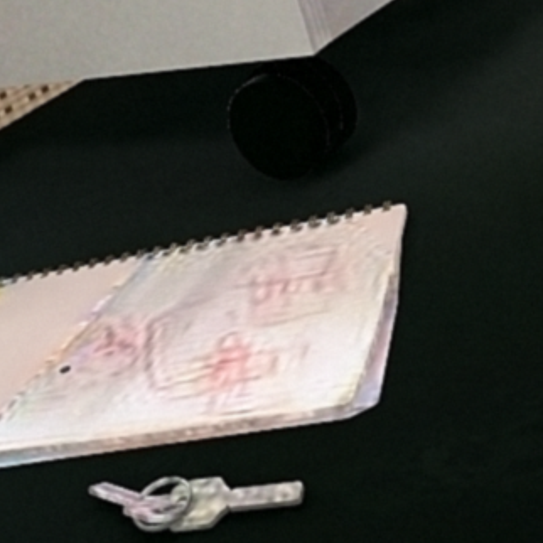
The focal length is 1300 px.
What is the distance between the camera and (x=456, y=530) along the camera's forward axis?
1.111ft

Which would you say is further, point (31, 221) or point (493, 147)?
point (31, 221)

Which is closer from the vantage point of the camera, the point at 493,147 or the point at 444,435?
the point at 444,435

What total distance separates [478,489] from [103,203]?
35.5 cm

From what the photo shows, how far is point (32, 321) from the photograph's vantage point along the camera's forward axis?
539mm

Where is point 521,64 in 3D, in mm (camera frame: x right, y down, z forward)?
(125, -104, 655)

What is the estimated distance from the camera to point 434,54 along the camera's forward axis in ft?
2.35

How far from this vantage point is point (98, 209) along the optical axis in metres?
0.66

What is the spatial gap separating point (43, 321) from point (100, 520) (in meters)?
0.16

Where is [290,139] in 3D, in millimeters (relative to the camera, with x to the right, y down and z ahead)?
(9, -60, 590)

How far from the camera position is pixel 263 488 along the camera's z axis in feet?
1.23

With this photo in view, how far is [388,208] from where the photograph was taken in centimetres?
53.0

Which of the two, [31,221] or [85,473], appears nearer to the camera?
[85,473]

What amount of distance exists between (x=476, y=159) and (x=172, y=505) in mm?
244

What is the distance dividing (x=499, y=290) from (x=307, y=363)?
7.1 centimetres

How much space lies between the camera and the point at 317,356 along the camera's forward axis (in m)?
0.43

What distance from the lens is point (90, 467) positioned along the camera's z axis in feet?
1.39
